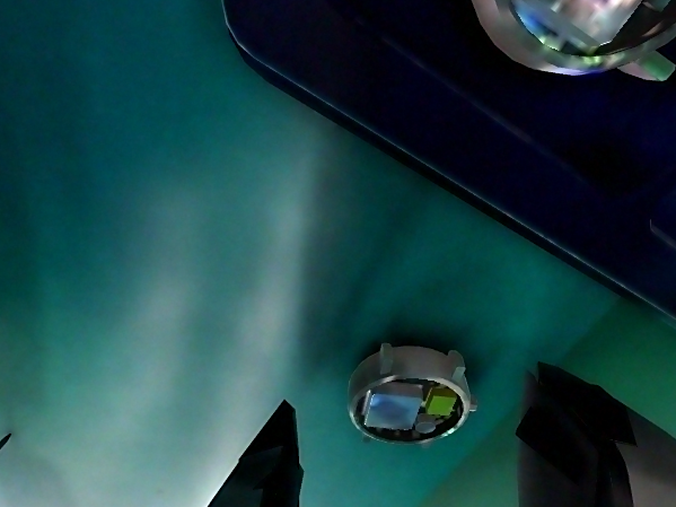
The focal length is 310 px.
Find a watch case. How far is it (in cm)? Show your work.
Location: (431, 396)
Opposite edges: (347, 391), (477, 401)
Size in pixels = √((477 − 347)² + (401 − 391)²) = 130 px
Physical size ≈ 4.1 cm
Depth = focal length × physical size / size in pixels = 310 × 4.1 / 130 = 9.8 cm
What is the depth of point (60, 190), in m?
0.070
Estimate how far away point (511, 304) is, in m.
0.086
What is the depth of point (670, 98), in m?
0.055
